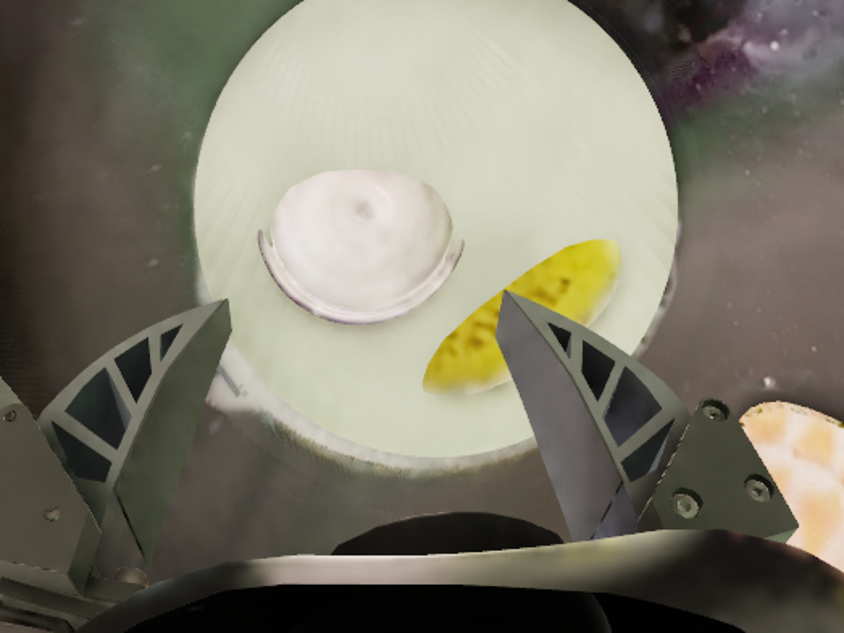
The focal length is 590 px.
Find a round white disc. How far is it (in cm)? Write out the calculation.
Position in the image: (321, 225)
Edges: (280, 287), (441, 199)
Apparent span = √((441 - 280)² + (287 - 199)²) = 183 px
Real span ≈ 8.8 cm
Distance = focal length · real span / apparent span = 590 · 8.8 / 183 = 28.4 cm
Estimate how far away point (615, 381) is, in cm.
11.0
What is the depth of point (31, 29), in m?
0.21
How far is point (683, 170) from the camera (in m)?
0.28
